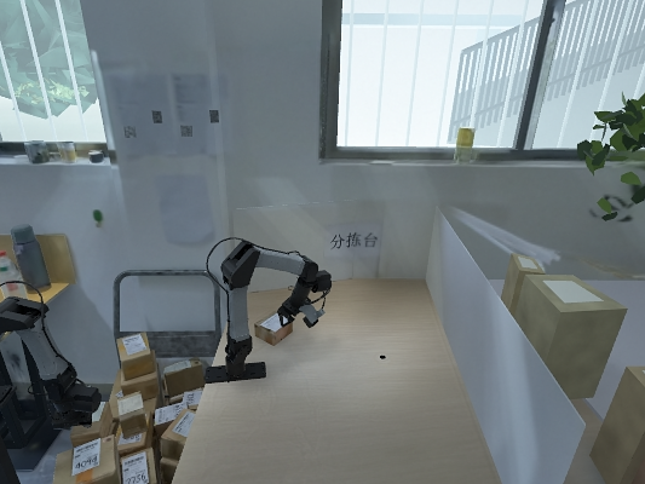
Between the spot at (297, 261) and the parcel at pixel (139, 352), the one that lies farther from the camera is the parcel at pixel (139, 352).
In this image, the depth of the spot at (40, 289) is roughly 6 ft.
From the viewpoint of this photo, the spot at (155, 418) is 5 ft away.
